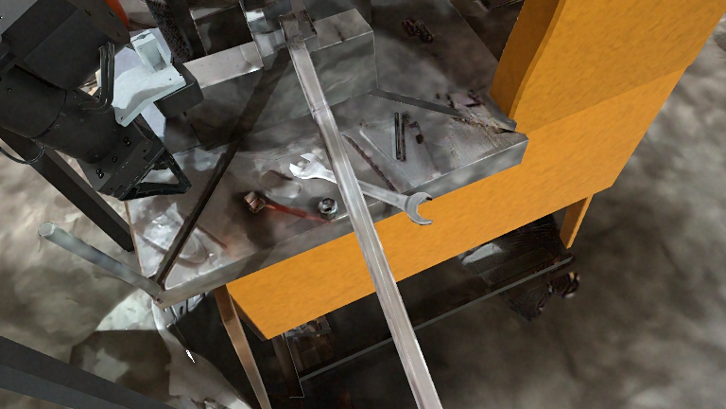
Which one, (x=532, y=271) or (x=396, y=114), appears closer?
(x=396, y=114)

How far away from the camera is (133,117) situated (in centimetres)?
45.8

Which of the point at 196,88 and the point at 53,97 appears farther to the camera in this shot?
the point at 196,88

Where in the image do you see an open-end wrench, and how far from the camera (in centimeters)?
(386, 194), 60.3 centimeters

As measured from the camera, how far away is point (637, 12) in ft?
1.883

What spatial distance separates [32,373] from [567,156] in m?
0.850

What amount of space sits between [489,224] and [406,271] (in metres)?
0.167

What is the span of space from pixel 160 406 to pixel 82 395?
1.008 ft

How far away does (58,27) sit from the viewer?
1.206 ft

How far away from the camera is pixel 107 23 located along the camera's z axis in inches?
15.39

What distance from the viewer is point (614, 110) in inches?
29.69

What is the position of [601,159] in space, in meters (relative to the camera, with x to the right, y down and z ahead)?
(0.409, -0.077, 0.884)

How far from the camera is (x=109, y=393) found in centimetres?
91.6

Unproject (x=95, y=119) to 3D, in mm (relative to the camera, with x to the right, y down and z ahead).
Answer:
(-229, -73, 443)

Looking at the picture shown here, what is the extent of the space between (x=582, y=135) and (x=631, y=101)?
0.266 feet

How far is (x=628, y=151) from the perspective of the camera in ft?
2.973

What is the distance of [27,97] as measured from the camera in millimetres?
393

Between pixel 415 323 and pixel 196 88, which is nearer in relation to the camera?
pixel 196 88
